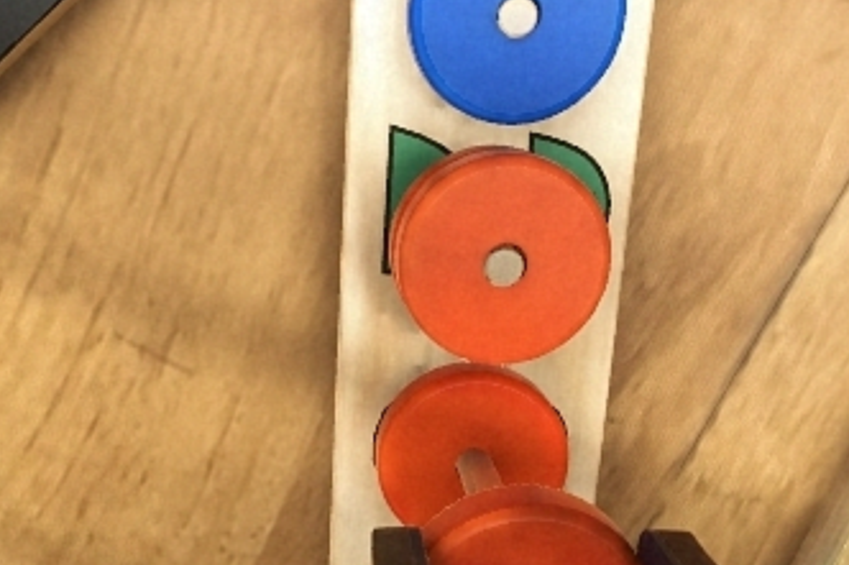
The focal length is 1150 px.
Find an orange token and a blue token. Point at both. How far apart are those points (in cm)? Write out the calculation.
Orange token: pixel (446, 308), depth ≈ 20.0 cm
Blue token: pixel (456, 39), depth ≈ 19.5 cm
Gap in the image plane ≈ 4.5 cm
Depth gap = 20.0 - 19.5 = 0.5 cm
Total distance = √(gap in the image plane² + depth gap²) = √(4.5² + 0.5²) = 4.5 cm
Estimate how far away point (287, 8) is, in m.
0.22
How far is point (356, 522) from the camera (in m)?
0.23
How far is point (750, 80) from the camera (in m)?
0.22
